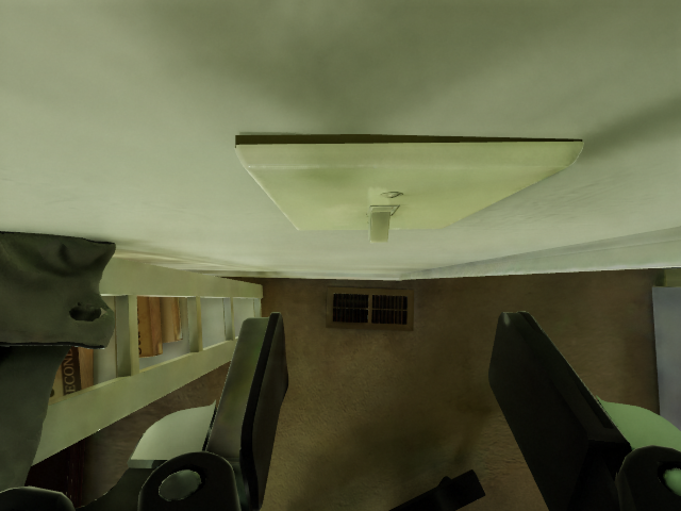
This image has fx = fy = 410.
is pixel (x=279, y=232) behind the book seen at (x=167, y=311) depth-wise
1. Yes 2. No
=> 2. No
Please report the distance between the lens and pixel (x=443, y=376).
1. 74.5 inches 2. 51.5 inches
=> 2. 51.5 inches
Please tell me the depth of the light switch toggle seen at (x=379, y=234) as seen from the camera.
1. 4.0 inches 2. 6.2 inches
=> 2. 6.2 inches
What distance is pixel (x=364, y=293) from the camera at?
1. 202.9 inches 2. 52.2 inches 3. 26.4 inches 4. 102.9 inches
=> 2. 52.2 inches
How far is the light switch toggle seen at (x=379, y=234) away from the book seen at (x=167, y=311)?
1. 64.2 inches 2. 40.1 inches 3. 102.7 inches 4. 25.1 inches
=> 4. 25.1 inches
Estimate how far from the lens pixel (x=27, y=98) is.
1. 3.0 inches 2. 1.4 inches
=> 1. 3.0 inches
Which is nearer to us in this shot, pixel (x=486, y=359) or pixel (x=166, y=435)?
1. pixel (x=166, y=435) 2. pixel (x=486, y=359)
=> 1. pixel (x=166, y=435)
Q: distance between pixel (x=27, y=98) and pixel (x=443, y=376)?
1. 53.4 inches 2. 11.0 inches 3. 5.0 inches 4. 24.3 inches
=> 1. 53.4 inches
